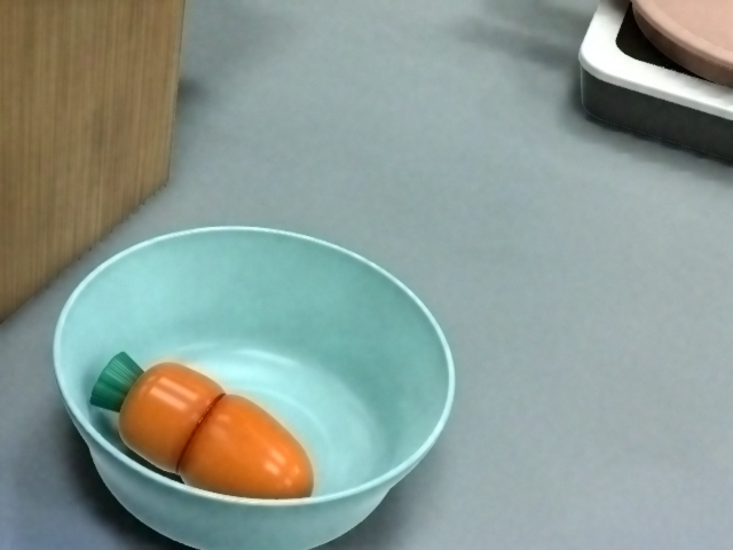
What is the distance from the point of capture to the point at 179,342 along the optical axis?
0.520m

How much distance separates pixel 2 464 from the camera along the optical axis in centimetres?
48.0

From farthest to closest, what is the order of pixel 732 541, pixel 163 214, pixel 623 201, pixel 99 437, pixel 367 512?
1. pixel 623 201
2. pixel 163 214
3. pixel 732 541
4. pixel 367 512
5. pixel 99 437

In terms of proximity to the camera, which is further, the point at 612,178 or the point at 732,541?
the point at 612,178

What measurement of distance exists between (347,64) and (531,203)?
0.126 m

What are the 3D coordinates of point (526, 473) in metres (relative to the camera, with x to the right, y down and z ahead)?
(0.056, 0.070, 0.515)

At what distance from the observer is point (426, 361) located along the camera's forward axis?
491 millimetres

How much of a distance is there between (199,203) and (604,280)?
17.1 cm

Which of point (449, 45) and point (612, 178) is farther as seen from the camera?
point (449, 45)

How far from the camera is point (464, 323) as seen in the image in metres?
0.572

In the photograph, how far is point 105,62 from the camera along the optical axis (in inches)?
20.43

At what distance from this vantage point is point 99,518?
469 mm

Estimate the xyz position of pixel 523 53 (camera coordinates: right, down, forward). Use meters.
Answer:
(0.080, -0.113, 0.742)

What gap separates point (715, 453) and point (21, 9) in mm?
291

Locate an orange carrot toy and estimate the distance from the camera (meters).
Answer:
(174,438), 0.459 meters

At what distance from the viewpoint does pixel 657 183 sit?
0.670m

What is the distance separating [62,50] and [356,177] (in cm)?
18.0

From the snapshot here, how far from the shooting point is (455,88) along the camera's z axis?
2.313 feet

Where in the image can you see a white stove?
(612, 68)
